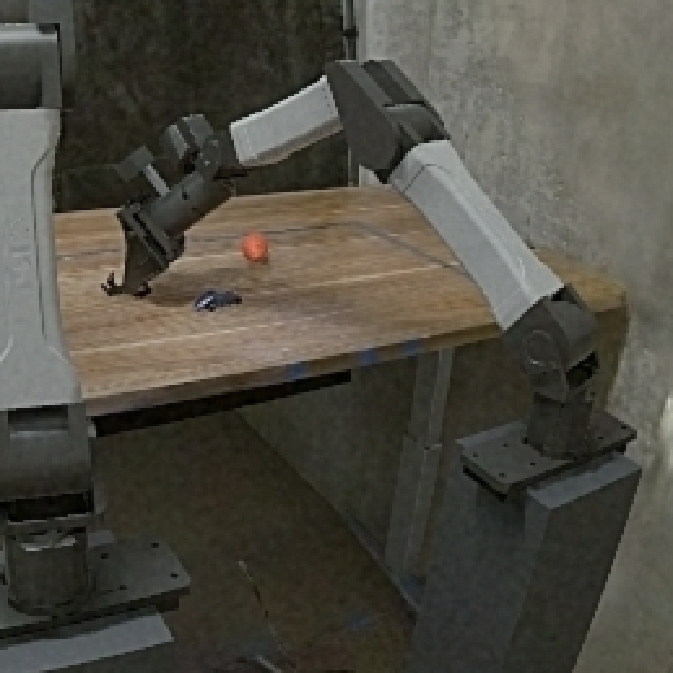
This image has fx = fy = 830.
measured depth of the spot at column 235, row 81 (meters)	1.6
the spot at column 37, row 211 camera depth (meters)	0.5
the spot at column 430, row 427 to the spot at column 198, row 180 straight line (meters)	0.9
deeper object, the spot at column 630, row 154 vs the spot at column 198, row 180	spot at column 630, row 154
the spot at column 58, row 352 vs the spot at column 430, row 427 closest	spot at column 58, row 352
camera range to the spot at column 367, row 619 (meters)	1.8
